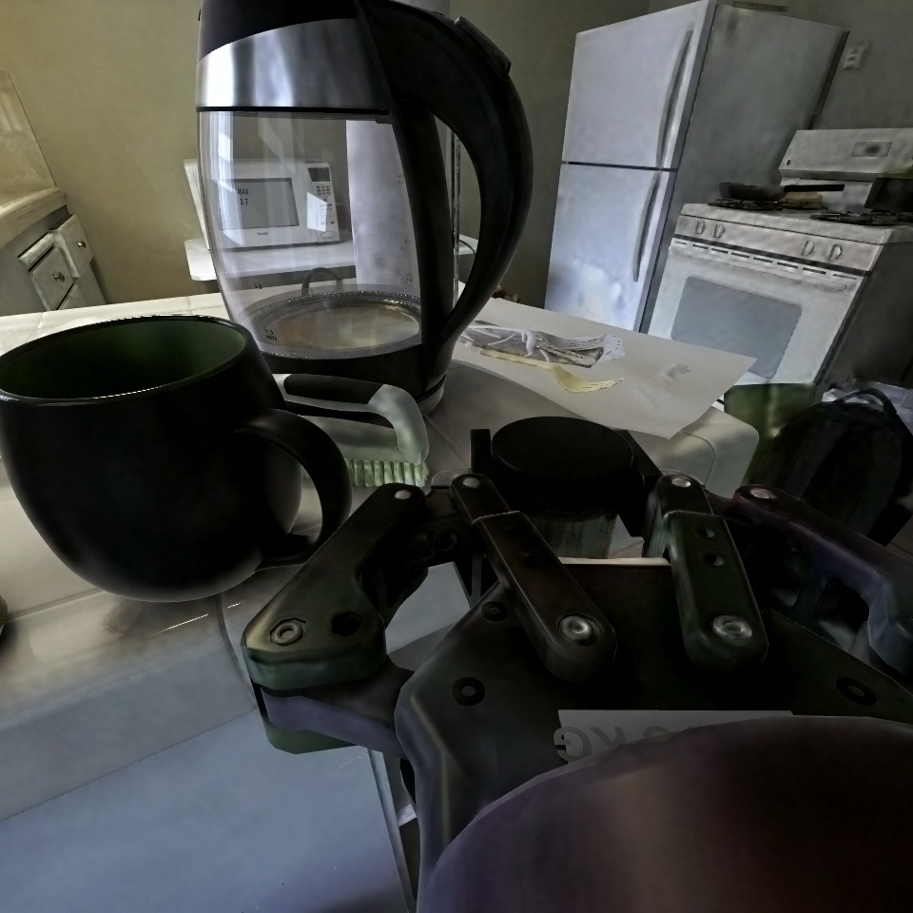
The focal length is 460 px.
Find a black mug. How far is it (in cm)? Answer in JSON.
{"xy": [117, 482], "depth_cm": 15.3}
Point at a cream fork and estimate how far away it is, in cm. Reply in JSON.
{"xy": [568, 380], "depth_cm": 39.5}
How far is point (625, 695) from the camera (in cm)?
7.1
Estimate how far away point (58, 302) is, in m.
1.428
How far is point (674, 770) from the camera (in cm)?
3.9
